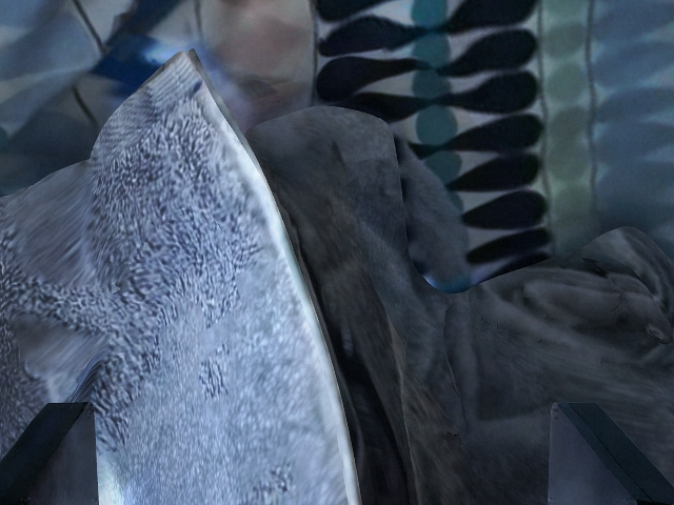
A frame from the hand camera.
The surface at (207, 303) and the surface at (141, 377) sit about four centimetres from each other.
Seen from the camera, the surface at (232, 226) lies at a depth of thirty centimetres.
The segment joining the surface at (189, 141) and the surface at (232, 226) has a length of three centimetres.
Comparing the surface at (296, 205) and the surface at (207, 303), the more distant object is the surface at (296, 205).
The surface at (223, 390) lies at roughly twenty-nine centimetres from the camera.
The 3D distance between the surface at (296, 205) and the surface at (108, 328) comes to eight centimetres.
